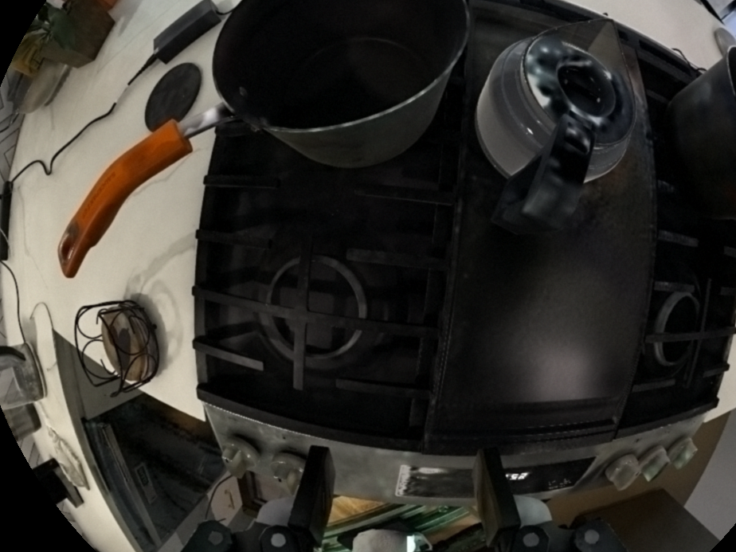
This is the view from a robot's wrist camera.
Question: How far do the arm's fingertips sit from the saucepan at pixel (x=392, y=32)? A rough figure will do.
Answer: About 32 cm.

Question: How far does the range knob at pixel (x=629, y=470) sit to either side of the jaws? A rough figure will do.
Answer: 31 cm right.

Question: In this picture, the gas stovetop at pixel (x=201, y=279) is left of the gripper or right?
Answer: Left.

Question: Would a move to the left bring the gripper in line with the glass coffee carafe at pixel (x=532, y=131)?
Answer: No.

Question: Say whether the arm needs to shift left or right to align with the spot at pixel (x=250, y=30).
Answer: Left.

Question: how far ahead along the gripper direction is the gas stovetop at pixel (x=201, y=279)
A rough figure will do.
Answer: About 17 cm.

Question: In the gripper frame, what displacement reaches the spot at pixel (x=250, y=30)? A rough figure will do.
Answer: 12 cm left, 23 cm up, 13 cm forward.

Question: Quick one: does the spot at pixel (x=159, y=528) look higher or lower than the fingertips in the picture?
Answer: Lower.

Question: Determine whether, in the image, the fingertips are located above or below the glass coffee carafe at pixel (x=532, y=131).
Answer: Below.

